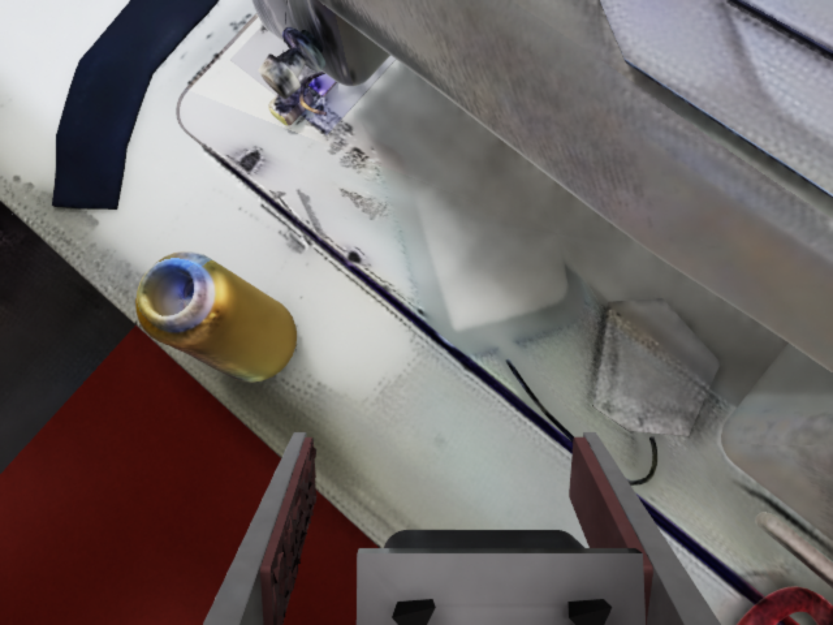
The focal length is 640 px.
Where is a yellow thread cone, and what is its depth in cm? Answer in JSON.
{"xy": [181, 319], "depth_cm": 25.0}
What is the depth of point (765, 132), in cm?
14.2
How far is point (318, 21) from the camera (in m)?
0.26
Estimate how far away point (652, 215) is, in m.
0.19
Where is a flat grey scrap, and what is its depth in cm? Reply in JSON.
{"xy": [639, 354], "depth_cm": 33.6}
